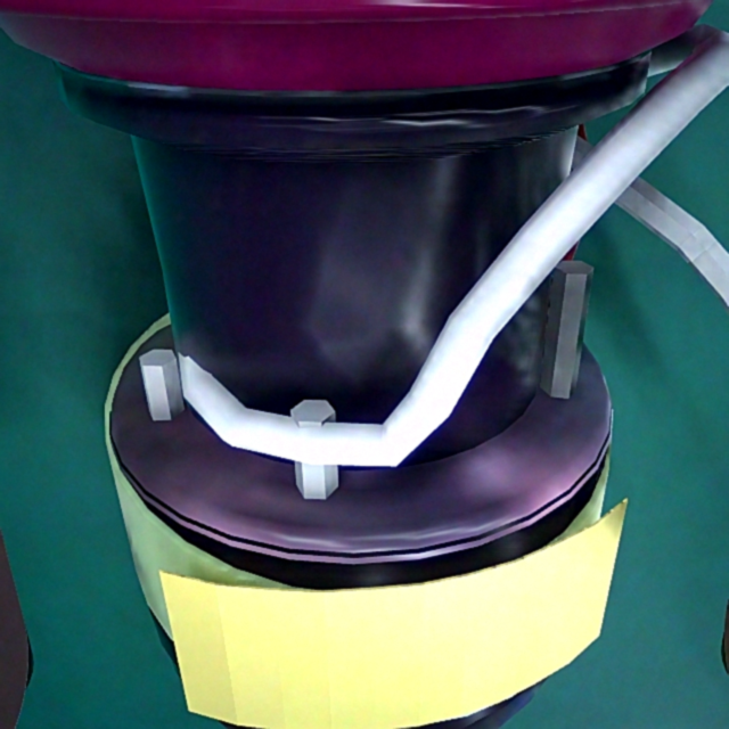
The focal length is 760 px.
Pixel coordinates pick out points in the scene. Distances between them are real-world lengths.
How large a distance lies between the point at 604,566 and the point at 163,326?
69 mm

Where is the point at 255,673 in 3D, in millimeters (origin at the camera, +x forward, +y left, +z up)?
(80, 11, -33)

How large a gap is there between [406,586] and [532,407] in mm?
29

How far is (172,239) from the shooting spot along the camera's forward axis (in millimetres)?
76

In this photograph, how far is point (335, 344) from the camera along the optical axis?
0.073 meters

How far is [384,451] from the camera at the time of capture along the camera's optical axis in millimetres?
70

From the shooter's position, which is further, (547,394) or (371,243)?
(547,394)

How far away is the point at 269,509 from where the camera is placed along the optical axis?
7.6 centimetres

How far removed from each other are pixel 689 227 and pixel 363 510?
4.7 cm

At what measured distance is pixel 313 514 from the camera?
76 millimetres

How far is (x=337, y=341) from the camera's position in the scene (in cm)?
7.3

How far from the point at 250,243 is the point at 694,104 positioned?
0.039 m

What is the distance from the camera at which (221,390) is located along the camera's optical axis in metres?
0.079

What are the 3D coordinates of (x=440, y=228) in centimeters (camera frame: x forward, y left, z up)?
(6.8, -0.7, 1.2)

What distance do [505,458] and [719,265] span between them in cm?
3.2

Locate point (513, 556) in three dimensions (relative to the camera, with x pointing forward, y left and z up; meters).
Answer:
(0.080, -0.016, -0.020)

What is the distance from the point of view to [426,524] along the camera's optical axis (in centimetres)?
7.5

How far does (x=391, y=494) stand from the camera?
78 millimetres

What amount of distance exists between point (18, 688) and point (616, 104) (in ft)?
0.276

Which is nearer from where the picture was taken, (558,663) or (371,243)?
(371,243)
